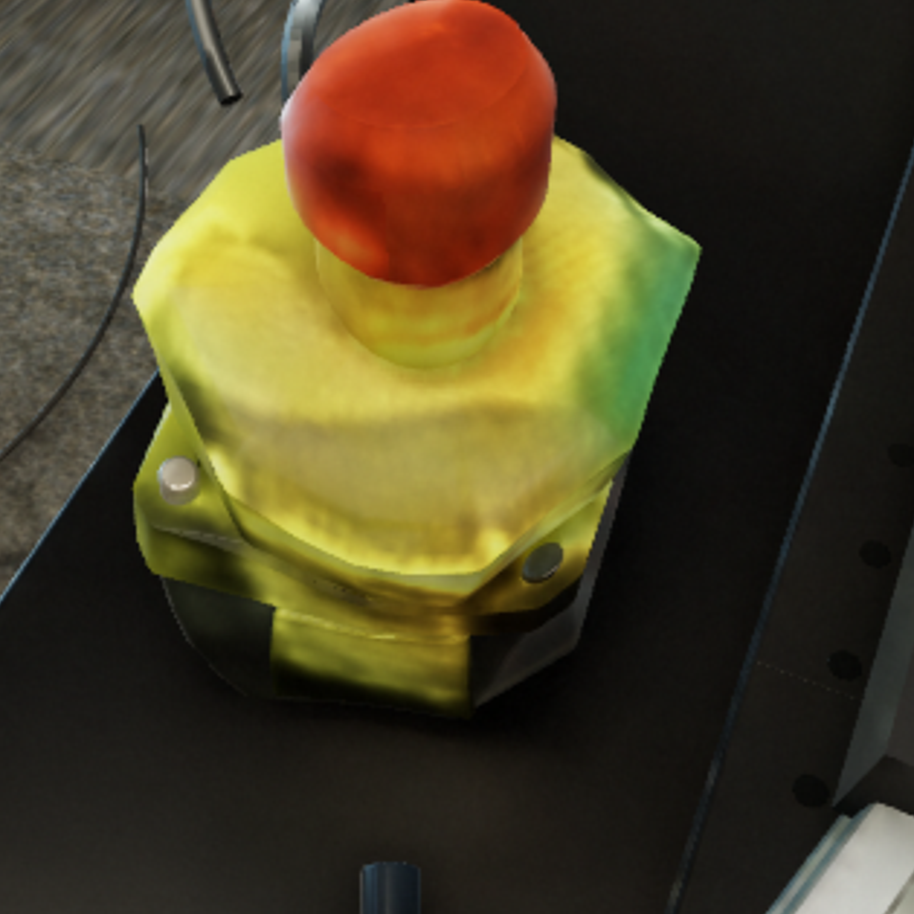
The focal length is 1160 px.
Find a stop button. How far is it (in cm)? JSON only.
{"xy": [320, 538], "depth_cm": 16.4}
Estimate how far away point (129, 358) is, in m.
1.25
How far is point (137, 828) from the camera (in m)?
0.20
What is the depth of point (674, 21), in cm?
32.4
